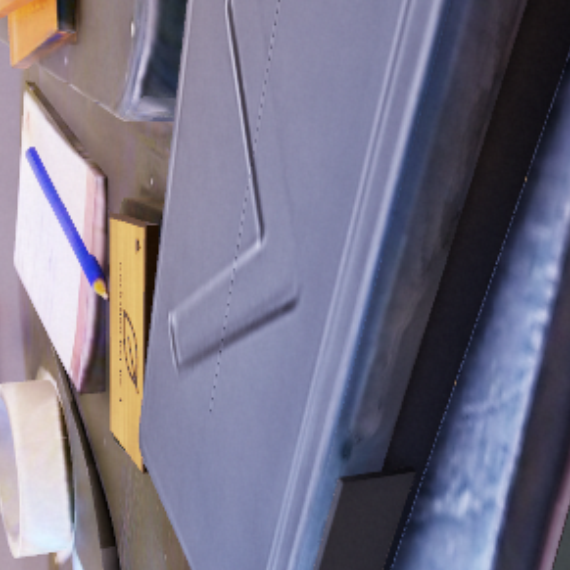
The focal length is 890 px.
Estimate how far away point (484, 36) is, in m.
0.106
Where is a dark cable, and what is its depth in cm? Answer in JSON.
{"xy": [104, 537], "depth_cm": 35.8}
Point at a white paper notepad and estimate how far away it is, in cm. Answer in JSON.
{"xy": [83, 198], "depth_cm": 33.6}
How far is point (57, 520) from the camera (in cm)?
42.6
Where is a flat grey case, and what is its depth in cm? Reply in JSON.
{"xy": [310, 132], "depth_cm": 13.4}
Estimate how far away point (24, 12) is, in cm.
29.0
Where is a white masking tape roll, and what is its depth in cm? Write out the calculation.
Position in the image: (44, 465)
Edge pixels: (25, 381), (42, 553)
Size in the image = sqrt((42 - 25)^2 + (553 - 381)^2) = 173 px
Real size ≈ 8.5 cm
Distance = focal length * real size / size in the image = 890 * 8.5 / 173 = 43.7 cm
